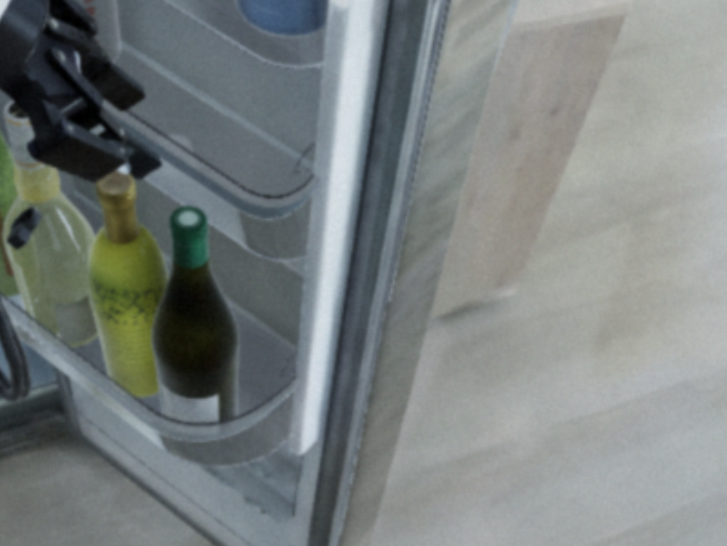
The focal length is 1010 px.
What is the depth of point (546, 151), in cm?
163.5
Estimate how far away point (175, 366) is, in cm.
84.8
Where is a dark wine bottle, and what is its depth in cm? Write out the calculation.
Position in the image: (202, 383)
Opposite edges: (154, 313), (234, 313)
Apparent size = 234 - 154 = 80 px
True size ≈ 6.5 cm
Distance = focal length × true size / apparent size = 1010 × 6.5 / 80 = 82.1 cm
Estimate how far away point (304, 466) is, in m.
1.110
